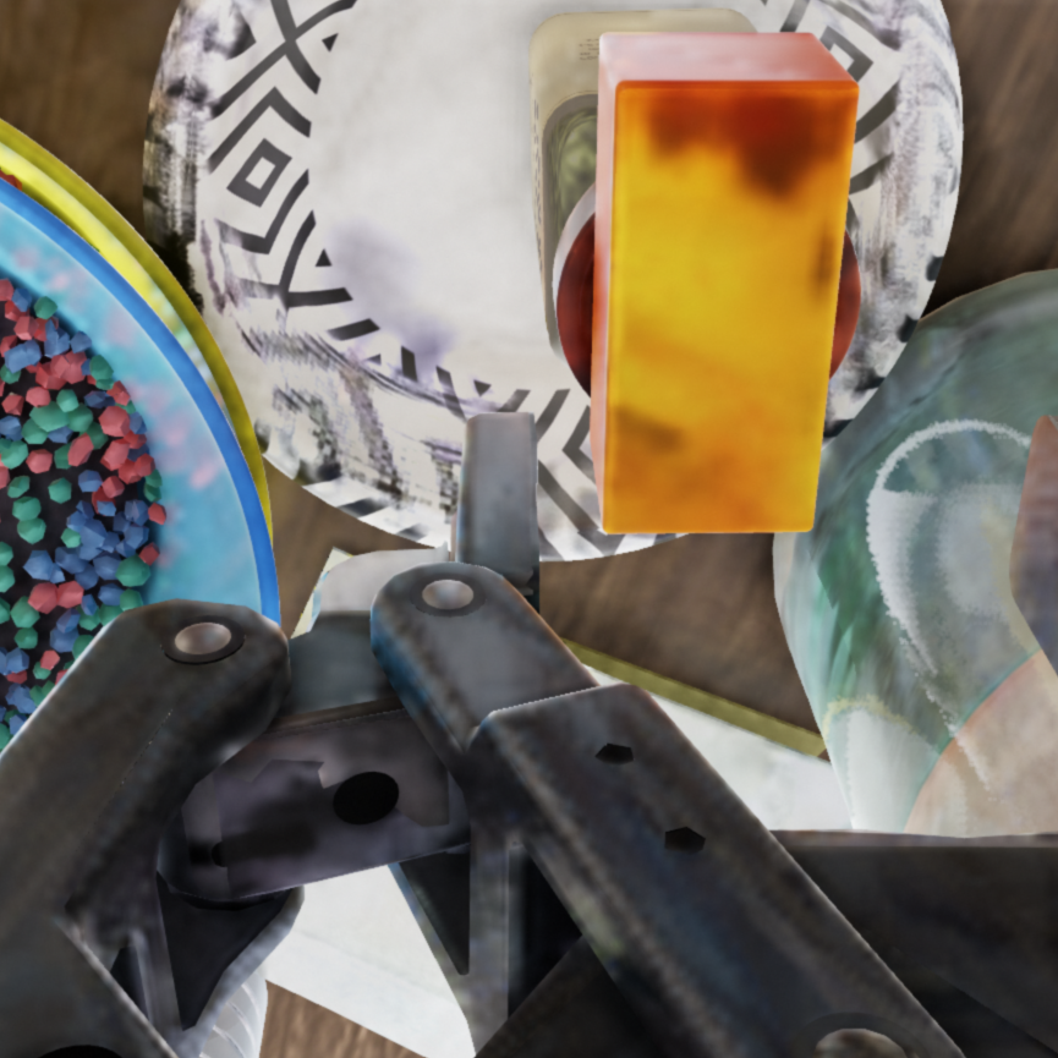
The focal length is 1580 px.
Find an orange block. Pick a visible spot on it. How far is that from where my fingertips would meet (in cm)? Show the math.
Where the fingertips would meet: pixel (773, 474), depth ≈ 17.3 cm
Orange block: pixel (695, 108), depth ≈ 18.3 cm
Forward = object depth - fingertip depth = 18.3 - 17.3 = 1.0 cm
Right of the fingertips ≈ -0.8 cm
Down from the fingertips ≈ -4.3 cm
Straight-line distance = √(forward² + right² + down²) = √(1.0² + (-0.8)² + (-4.3)²) = 4.5 cm
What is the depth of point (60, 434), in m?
0.311
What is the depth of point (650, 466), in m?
0.206
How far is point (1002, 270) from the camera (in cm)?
34.1
